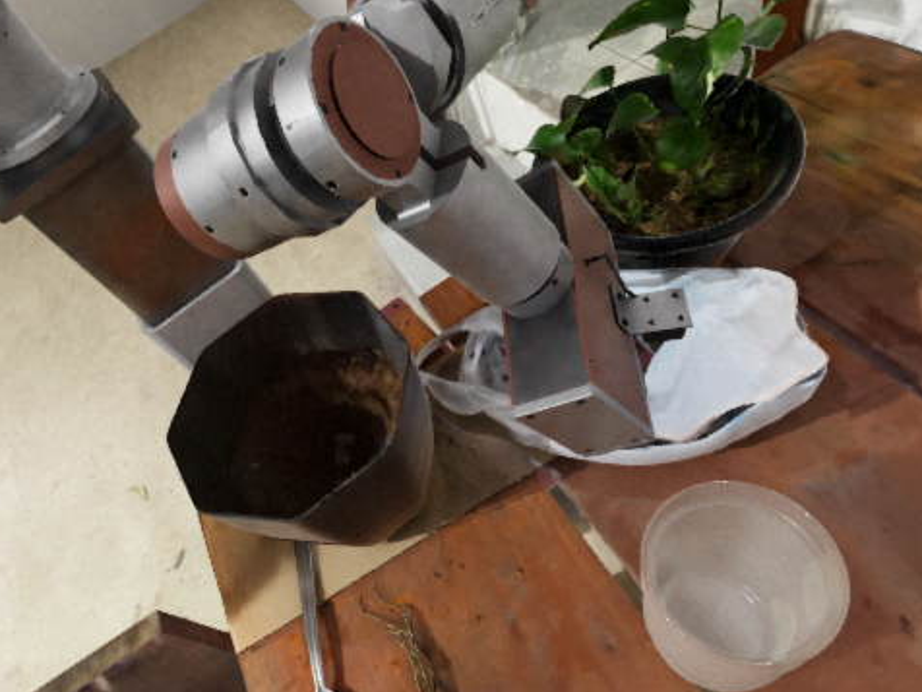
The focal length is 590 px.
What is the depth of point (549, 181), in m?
0.337
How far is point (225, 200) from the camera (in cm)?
23.7
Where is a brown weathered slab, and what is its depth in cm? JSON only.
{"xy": [150, 669], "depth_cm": 50.7}
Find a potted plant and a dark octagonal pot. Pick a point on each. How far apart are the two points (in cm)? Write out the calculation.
Potted plant: at (713, 171), depth: about 48.7 cm
Dark octagonal pot: at (233, 452), depth: about 46.9 cm
Difference across the image: about 45.6 cm
Depth difference = 48.7 - 46.9 = 1.8 cm
Straight-line distance = sqrt(difference across the image^2 + depth difference^2) = sqrt(45.6^2 + 1.8^2) = 45.6 cm
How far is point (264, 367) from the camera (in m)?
0.482
